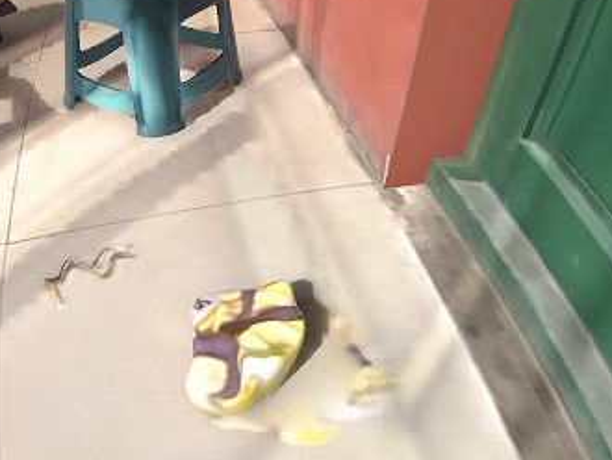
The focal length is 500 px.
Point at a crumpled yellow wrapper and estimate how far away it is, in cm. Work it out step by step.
Position in the image: (242, 371)
Opposite edges: (193, 342), (298, 352)
Size in the image = sqrt((298 - 193)**2 + (352 - 342)**2) = 105 px
True size ~ 11.8 cm
Distance from the camera = focal length * true size / size in the image = 500 * 11.8 / 105 = 56.2 cm
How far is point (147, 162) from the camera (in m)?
0.811
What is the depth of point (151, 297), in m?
0.643
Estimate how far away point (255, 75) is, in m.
1.015
